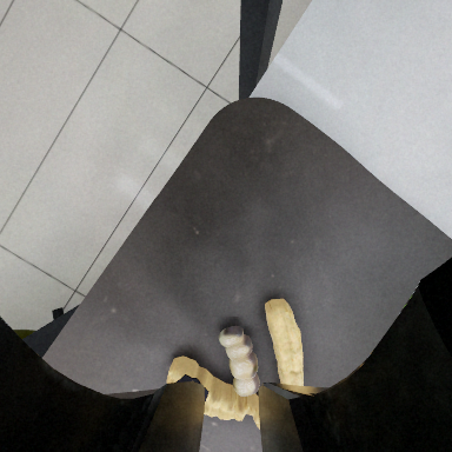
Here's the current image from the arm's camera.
- From the tips of the fingers, how far forward along the approach axis is the spot at pixel (272, 6)? Round it.
- 21 centimeters
- Should the arm shift up or down, in the image from its camera, to be aimed at the spot at pixel (272, 6)?
- up
- How do I reposition the tool tip sideways and up or down so it's aimed at the spot at pixel (211, 299)? Round it.
- 1 centimeter to the left, then 2 centimeters up
- how far is the spot at pixel (272, 6) off the gripper centerline, left or right? Round it.
- 5 centimeters to the right
- What is the depth value of the dental bridge? Round it.
- 10 centimeters
- Robot, is the spot at pixel (187, 344) under 2 centimeters from your finger tips?
- no
